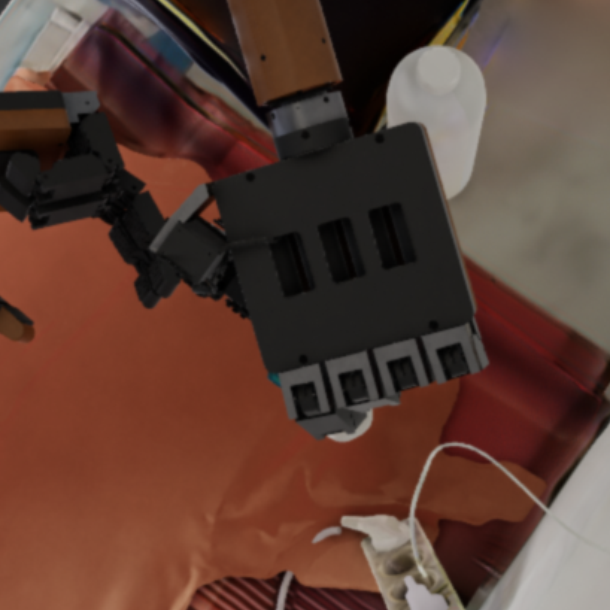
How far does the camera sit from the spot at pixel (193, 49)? 124.2 cm.
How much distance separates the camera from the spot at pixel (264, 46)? 77.6 cm.
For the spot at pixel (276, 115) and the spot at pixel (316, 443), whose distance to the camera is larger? The spot at pixel (316, 443).
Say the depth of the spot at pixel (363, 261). 78.9 cm.
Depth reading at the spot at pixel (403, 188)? 78.0 cm.
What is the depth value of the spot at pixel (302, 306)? 79.9 cm.
